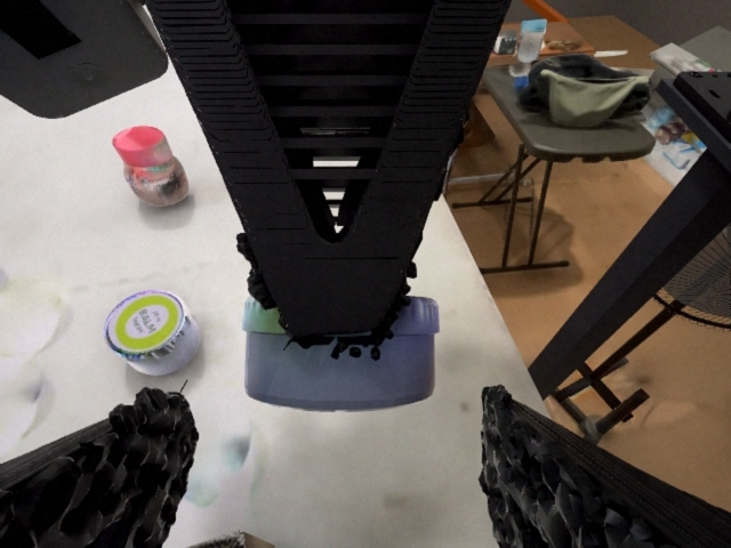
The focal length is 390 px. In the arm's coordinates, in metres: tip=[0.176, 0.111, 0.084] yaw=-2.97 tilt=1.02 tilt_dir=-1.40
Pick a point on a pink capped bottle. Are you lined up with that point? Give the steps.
Pink capped bottle: pixel (170, 175)
Going straight down, the gripper lands at: (347, 507)
Error right in the image ≈ -0.129 m
Error up in the image ≈ 0.197 m
Image right, in the arm's axes = (cos(yaw), sin(yaw)) = (cos(-2.97), sin(-2.97)) = (-0.985, -0.171)
Image up, in the arm's axes = (-sin(yaw), cos(yaw)) = (0.171, -0.985)
Move = error right × image right + error up × image up = -0.129 × (-0.985, -0.171) + 0.197 × (0.171, -0.985) = (0.161, -0.172) m
New position = tip + move = (0.176, 0.111) + (0.161, -0.172) = (0.337, -0.061) m
Distance to move = √(0.161² + (-0.172)²) = 0.236 m
Lined up (within 0.02 m)? 0.236 ≥ 0.02, so no
